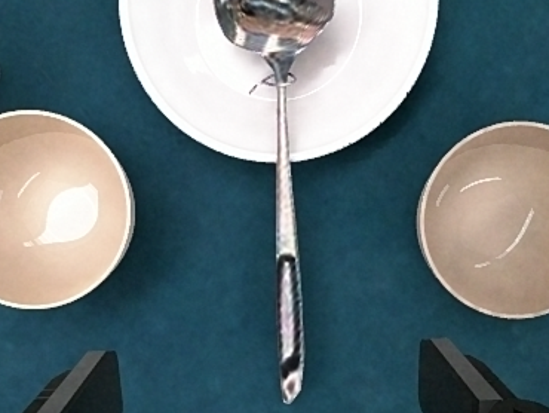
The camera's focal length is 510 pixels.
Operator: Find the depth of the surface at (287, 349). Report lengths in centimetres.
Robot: 32.2
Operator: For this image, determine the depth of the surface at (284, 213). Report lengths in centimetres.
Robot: 32.4
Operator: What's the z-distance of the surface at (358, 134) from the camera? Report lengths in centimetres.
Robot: 33.1
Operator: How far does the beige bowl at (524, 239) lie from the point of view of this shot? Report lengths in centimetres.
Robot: 35.3
